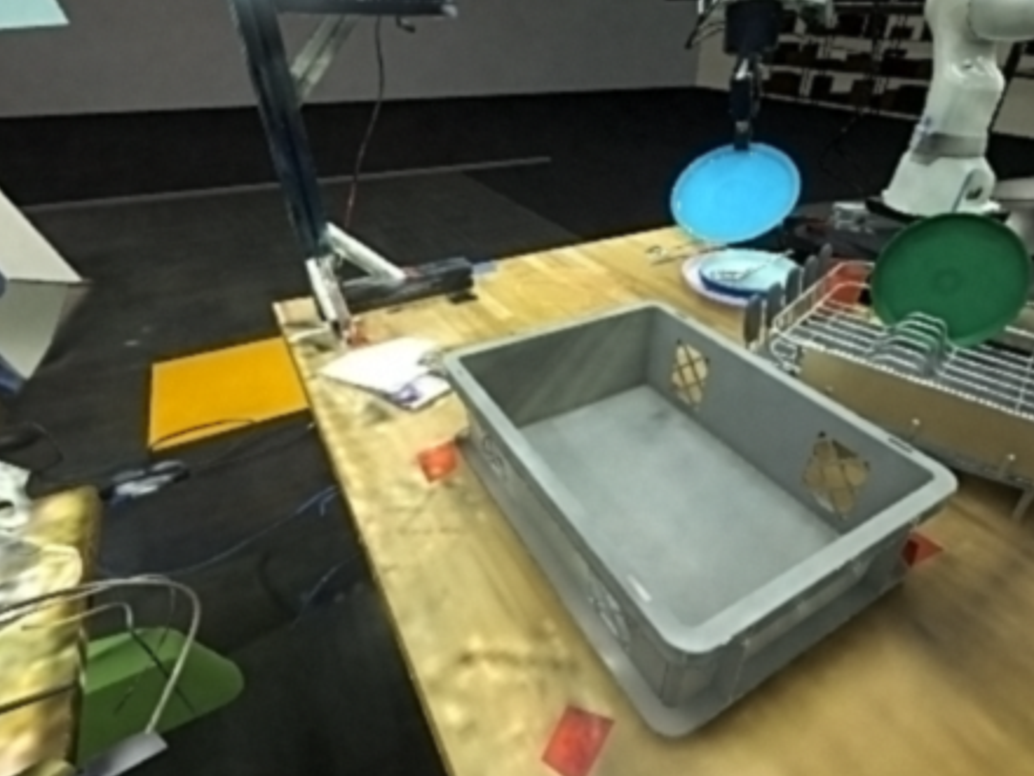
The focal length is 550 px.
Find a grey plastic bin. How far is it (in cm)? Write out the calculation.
Location: (706, 538)
Endpoints: (599, 311), (823, 635)
Apparent span = √((823 − 599)² + (635 − 311)²) = 394 px
Real span ≈ 40.9 cm
Distance = focal length × real span / apparent span = 550 × 40.9 / 394 = 57.1 cm
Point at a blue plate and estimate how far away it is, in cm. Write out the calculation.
Location: (746, 186)
Endpoints: (673, 193), (799, 193)
Apparent span = 799 − 673 = 126 px
Real span ≈ 17.7 cm
Distance = focal length × real span / apparent span = 550 × 17.7 / 126 = 77.3 cm
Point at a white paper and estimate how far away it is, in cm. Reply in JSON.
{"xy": [385, 371], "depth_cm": 74.8}
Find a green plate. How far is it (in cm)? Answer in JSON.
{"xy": [927, 273], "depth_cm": 77.3}
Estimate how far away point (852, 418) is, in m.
0.507
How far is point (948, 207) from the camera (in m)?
1.021
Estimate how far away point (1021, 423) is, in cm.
51.7
